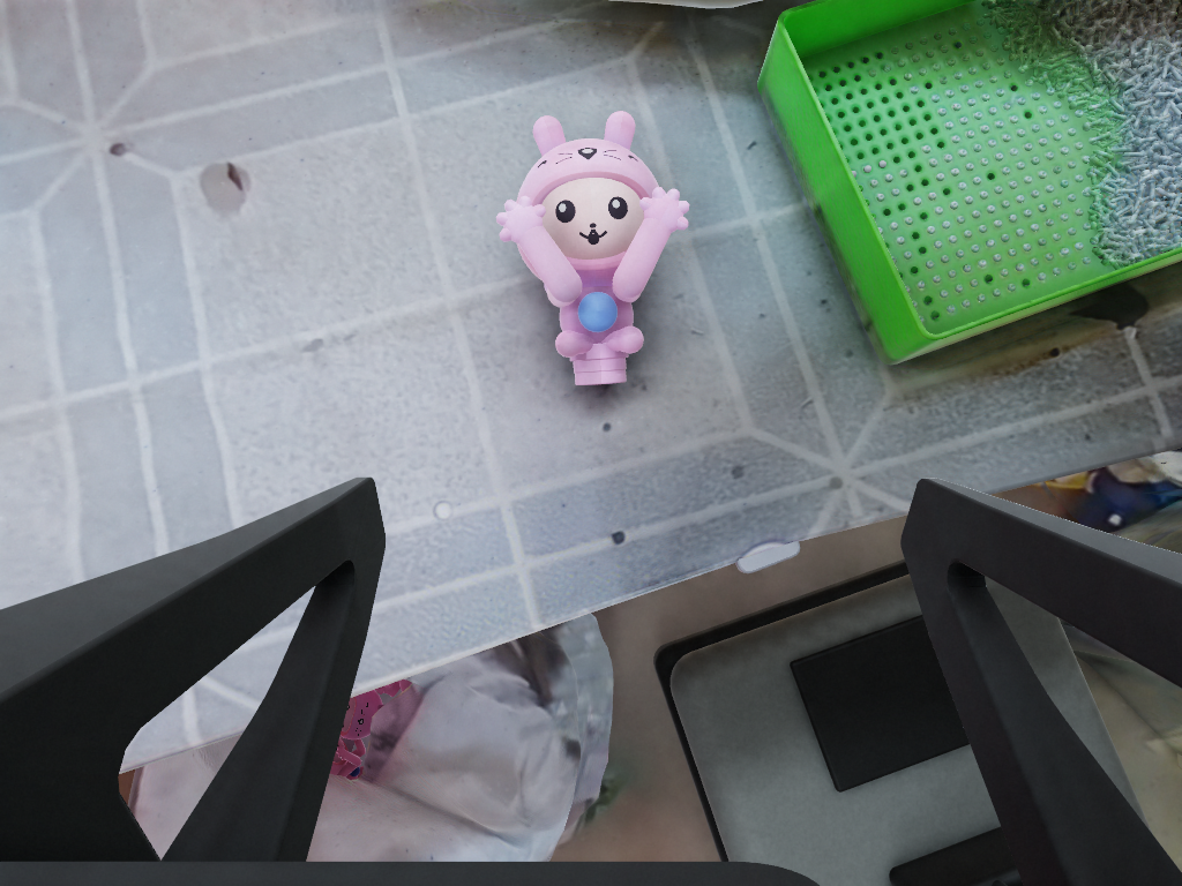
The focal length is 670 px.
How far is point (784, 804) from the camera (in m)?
0.76
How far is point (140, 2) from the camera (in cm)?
31.5
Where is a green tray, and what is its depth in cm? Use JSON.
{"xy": [926, 257], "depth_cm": 28.5}
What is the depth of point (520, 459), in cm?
28.0
